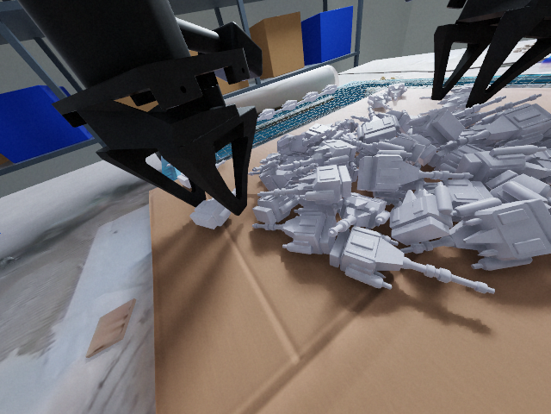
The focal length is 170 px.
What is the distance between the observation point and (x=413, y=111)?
257 millimetres

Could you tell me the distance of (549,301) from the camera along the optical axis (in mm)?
75

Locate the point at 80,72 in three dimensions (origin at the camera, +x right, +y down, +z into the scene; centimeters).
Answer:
(-8.7, -6.0, 7.6)

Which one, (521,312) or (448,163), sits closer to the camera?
(521,312)

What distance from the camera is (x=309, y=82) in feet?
1.687

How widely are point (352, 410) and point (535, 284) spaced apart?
0.338ft

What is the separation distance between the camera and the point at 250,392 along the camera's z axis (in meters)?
0.074

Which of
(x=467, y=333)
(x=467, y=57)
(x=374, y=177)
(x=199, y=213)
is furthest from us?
(x=467, y=57)

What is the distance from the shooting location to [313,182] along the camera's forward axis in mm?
115

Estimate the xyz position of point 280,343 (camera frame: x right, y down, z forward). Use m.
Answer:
(0.002, 0.068, 0.085)

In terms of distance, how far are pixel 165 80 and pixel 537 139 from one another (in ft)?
0.775

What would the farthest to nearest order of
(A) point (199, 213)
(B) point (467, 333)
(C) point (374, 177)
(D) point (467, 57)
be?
(D) point (467, 57), (A) point (199, 213), (C) point (374, 177), (B) point (467, 333)

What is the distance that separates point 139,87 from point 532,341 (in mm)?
180

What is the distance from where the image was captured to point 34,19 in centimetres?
6.7

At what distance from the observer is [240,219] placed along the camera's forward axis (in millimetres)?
159

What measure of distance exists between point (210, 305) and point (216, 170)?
83 millimetres

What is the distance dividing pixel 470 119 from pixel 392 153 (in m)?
0.123

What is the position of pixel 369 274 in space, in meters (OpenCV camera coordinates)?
(0.049, 0.035, 0.088)

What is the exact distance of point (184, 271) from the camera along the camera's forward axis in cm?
12.9

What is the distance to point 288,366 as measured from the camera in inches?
3.06

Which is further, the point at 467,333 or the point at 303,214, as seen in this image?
the point at 303,214

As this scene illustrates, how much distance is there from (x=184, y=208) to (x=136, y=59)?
138 mm

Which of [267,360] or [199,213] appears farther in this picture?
[199,213]
